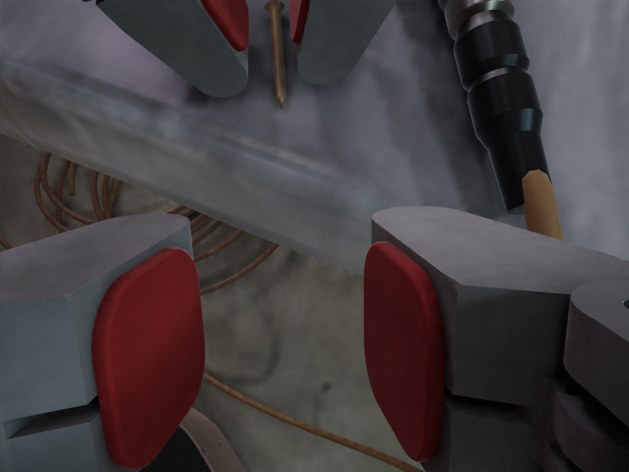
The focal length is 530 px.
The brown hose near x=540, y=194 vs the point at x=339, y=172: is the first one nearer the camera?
yep
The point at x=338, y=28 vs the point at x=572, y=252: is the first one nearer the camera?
nope
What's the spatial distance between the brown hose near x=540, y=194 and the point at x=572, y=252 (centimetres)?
9.0
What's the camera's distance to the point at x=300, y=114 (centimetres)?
19.7
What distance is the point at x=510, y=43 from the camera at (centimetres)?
17.4
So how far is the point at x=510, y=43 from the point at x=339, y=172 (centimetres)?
7.0
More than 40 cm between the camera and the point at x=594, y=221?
nope
